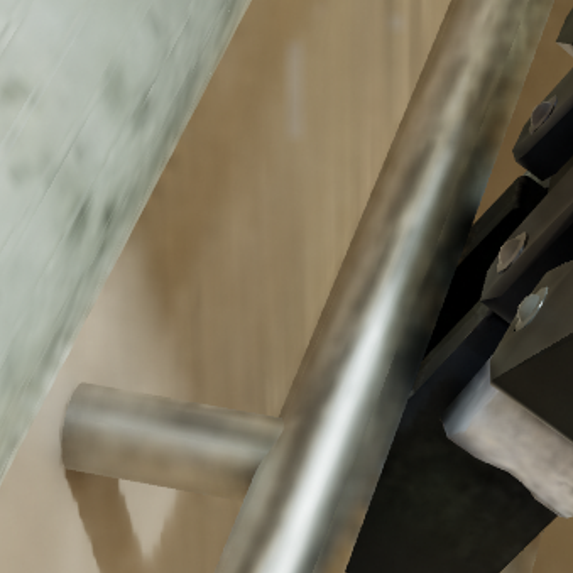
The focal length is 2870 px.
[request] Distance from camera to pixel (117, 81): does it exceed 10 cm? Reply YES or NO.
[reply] YES
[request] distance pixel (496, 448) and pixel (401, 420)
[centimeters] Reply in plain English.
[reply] Roughly 1.7 cm.
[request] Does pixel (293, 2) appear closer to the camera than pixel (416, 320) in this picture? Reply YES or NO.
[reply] NO
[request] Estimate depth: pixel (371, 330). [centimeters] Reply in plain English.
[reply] About 29.9 cm from the camera.
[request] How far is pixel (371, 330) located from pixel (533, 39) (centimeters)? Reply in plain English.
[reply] Roughly 6.2 cm in a straight line.
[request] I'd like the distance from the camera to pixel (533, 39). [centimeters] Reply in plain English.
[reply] The camera is 34.6 cm from pixel (533, 39).
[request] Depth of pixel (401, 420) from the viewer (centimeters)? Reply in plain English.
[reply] 30.5 cm from the camera.
